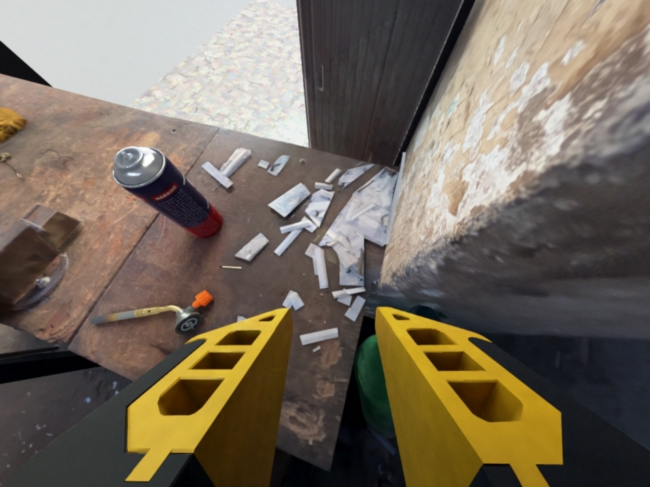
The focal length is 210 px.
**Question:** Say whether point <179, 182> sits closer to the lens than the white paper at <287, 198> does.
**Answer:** Yes.

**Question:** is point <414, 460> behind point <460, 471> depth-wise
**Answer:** Yes.

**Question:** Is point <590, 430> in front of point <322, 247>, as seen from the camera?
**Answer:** Yes.

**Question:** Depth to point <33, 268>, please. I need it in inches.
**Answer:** Approx. 13.7 inches.

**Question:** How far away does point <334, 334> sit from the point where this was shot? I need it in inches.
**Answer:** Approx. 13.2 inches.

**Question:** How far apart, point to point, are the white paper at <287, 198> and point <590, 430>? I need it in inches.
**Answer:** Approx. 16.5 inches.

